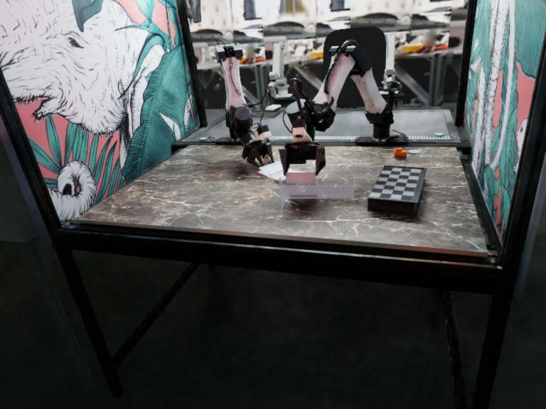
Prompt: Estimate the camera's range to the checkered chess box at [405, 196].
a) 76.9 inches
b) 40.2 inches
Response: b) 40.2 inches

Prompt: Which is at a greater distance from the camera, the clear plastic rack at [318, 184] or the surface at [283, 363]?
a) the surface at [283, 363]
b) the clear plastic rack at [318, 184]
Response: a) the surface at [283, 363]

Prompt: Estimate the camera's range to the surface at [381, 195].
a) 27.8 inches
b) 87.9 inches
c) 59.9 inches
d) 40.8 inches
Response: d) 40.8 inches

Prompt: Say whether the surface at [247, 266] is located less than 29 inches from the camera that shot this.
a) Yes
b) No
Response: b) No

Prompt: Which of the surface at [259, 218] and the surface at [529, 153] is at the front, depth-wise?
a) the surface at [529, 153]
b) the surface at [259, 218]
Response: a) the surface at [529, 153]

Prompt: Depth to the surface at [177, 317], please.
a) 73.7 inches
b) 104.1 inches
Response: a) 73.7 inches

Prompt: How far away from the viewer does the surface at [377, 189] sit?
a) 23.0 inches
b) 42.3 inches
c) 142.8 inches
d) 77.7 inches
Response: b) 42.3 inches

